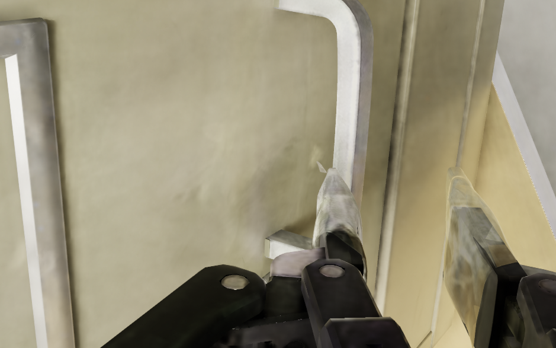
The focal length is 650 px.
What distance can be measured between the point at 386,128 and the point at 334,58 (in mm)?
64

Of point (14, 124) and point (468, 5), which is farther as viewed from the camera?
point (468, 5)

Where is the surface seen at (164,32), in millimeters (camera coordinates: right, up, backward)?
(-29, 36, -166)

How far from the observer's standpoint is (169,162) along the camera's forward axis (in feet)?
0.586

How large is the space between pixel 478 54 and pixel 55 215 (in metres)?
0.276

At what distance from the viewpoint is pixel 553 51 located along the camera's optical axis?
1.925 feet

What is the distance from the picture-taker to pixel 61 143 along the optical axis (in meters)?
0.147

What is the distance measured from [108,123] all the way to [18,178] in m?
0.026

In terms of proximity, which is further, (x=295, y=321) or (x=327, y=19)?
(x=327, y=19)

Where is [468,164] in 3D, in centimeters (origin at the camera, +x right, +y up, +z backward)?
(11.5, 0.6, -39.3)

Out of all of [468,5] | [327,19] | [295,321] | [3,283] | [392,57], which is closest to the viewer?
[295,321]

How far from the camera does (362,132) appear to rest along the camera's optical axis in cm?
20.0

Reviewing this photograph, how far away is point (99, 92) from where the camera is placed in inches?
6.02

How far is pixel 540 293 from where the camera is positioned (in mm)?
121

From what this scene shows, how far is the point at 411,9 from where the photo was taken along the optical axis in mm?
281

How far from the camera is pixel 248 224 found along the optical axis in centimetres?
21.9

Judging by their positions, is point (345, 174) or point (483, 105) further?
point (483, 105)

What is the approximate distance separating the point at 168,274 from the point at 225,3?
0.079 metres

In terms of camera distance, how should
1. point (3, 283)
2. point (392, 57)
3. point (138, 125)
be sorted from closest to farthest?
point (3, 283) → point (138, 125) → point (392, 57)

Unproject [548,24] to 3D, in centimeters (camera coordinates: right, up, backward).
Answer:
(24.7, 13.7, -59.8)

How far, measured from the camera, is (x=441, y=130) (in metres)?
0.343

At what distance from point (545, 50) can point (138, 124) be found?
495mm

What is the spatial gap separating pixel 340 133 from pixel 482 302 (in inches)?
2.96
